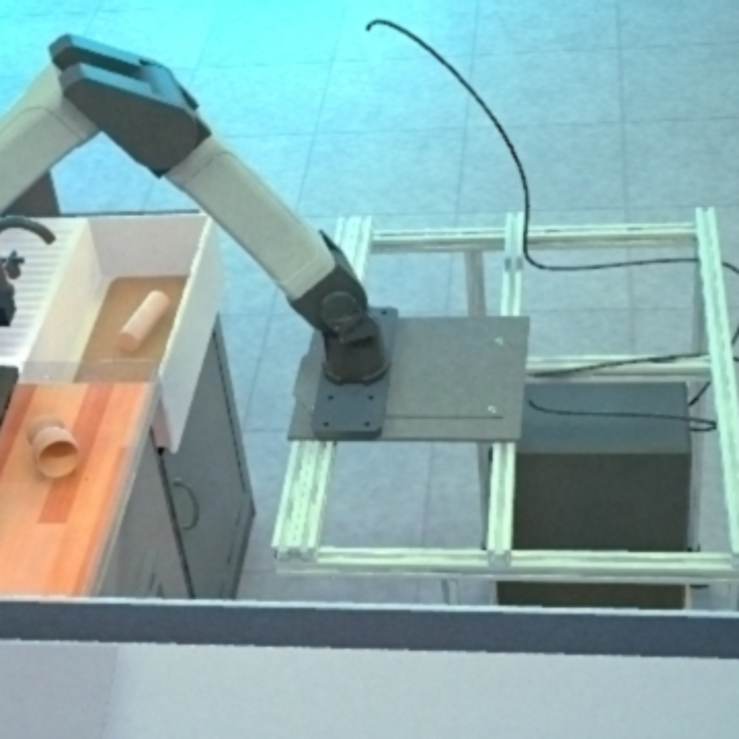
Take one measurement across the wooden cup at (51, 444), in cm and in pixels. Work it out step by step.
Real span ≈ 6.8 cm
Edge pixels: (37, 416), (65, 473)
Span in the image = √((65 - 37)² + (473 - 416)²) = 64 px
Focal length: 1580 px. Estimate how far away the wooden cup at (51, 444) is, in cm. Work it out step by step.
Depth = focal length × real span / span in the image = 1580 × 6.8 / 64 = 167.9 cm
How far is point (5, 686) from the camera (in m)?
1.189
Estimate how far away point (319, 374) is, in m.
1.606
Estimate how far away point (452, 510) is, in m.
2.300
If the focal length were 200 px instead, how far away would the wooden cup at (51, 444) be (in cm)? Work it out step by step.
Depth = focal length × real span / span in the image = 200 × 6.8 / 64 = 21.2 cm
